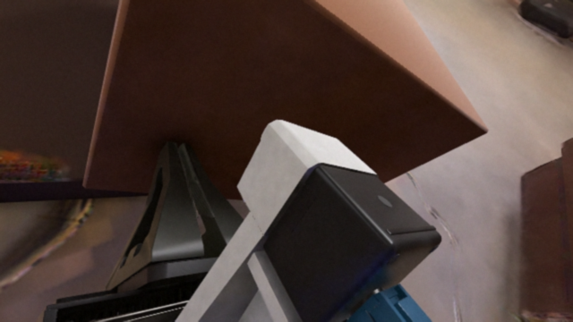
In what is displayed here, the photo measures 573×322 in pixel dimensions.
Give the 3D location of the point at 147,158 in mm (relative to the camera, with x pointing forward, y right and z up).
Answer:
(165, -89, 1)

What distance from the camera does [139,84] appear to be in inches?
4.49

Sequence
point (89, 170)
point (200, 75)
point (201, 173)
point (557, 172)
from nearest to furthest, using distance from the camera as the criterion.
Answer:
point (200, 75)
point (201, 173)
point (89, 170)
point (557, 172)

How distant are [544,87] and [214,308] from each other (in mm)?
1166

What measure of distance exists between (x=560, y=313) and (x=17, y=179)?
23.38 inches

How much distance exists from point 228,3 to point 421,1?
0.984 m

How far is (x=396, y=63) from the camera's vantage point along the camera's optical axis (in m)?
0.133

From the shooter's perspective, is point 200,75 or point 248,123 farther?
point 248,123

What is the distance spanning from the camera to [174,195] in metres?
0.120

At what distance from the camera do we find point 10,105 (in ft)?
0.755

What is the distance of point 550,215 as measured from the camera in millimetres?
421

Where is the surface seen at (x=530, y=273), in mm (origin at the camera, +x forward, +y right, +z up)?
(386, 362, -167)

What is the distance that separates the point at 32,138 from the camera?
224mm

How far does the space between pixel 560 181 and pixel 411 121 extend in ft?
1.542

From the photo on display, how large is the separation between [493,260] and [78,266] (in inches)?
20.78

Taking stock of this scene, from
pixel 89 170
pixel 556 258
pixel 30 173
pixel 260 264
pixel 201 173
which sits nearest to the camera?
pixel 260 264

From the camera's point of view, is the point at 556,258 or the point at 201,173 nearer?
the point at 201,173

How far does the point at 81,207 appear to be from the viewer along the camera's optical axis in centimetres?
25.0

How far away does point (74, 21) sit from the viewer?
297 mm

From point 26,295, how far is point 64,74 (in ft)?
0.665

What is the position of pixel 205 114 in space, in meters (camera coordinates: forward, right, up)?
(0.139, -0.043, 0.025)

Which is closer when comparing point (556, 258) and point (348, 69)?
point (348, 69)

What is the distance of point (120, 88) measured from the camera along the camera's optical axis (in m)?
0.114
